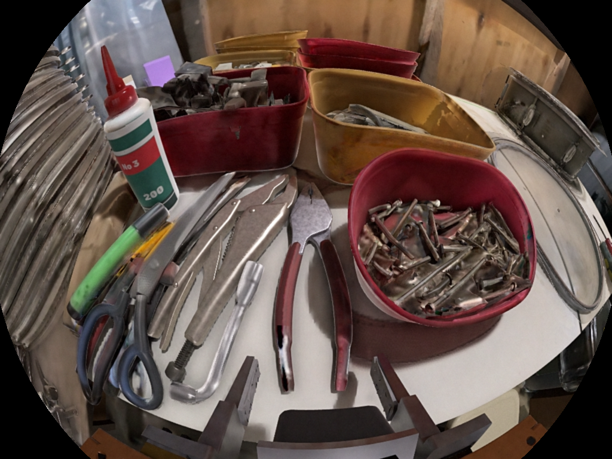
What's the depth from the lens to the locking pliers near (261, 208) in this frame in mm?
188
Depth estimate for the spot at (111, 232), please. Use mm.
172
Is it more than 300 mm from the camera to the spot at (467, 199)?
no
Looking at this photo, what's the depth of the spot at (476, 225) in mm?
174
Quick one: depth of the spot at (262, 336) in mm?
143
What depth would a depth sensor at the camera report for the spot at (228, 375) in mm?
125
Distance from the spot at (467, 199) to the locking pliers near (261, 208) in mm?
219
